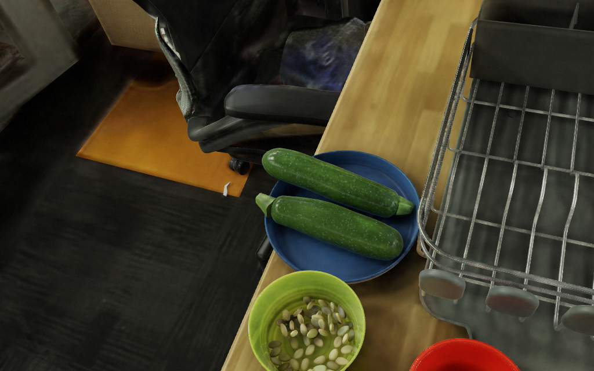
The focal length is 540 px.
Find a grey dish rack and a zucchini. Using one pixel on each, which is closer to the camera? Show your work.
Grey dish rack: at (512, 298), depth ≈ 44.6 cm
Zucchini: at (338, 224), depth ≈ 61.0 cm
Compare the depths: 44.6 < 61.0
Closer to the camera: grey dish rack
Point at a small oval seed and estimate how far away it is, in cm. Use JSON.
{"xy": [295, 363], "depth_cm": 56.2}
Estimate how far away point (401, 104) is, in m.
0.763
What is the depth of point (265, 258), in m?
1.393
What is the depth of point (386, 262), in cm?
62.1
